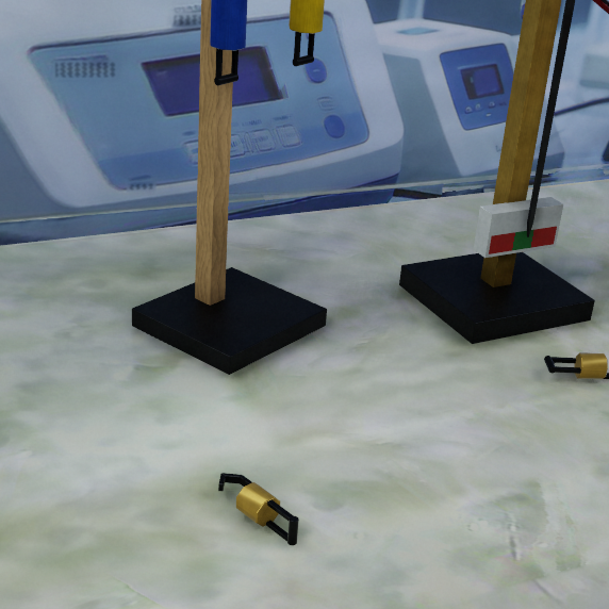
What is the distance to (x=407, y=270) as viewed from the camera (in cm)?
103.4

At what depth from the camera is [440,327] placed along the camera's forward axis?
0.986 meters

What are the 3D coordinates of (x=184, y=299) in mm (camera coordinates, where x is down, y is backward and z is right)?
(-4, -958, -100)

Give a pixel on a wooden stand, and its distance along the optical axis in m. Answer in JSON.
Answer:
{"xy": [505, 275], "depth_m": 1.013}

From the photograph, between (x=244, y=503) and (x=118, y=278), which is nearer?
(x=244, y=503)

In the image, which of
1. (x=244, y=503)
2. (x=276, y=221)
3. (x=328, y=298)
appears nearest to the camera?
(x=244, y=503)

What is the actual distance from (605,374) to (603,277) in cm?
21.4

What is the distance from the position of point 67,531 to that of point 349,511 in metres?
0.180

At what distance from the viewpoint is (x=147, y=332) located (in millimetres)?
934

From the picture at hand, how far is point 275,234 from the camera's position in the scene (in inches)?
44.83

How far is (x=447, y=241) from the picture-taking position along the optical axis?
115.6 centimetres

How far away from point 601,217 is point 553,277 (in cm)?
23.6

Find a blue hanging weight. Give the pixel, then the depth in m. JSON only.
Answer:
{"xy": [221, 31], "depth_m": 0.788}

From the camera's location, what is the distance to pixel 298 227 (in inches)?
45.66

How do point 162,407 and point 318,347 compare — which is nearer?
point 162,407

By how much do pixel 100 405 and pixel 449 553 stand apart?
28.5 cm

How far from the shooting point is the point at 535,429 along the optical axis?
0.848 m

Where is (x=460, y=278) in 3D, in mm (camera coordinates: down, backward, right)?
(-23, -1025, 140)

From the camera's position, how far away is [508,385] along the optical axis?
0.903 meters
